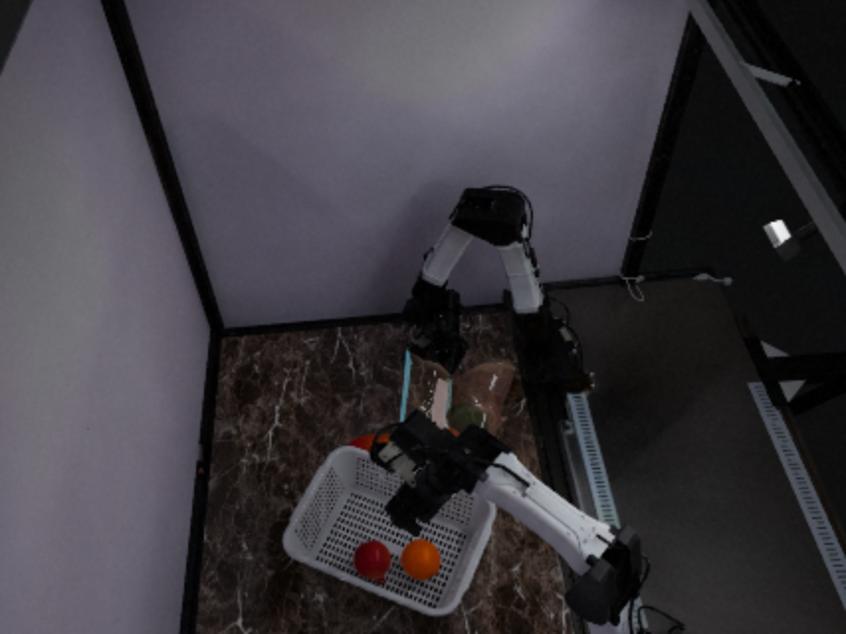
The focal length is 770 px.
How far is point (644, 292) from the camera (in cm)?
184.5
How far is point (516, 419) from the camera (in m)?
1.681
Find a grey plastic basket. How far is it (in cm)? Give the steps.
Location: (343, 470)
Endpoints: (303, 493), (477, 564)
Apparent size = sqrt((477 - 303)^2 + (564 - 493)^2) = 188 px
Real size: about 35.6 cm
Distance from the camera = focal length * real size / apparent size = 770 * 35.6 / 188 = 145.8 cm
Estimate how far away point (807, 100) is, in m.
1.034
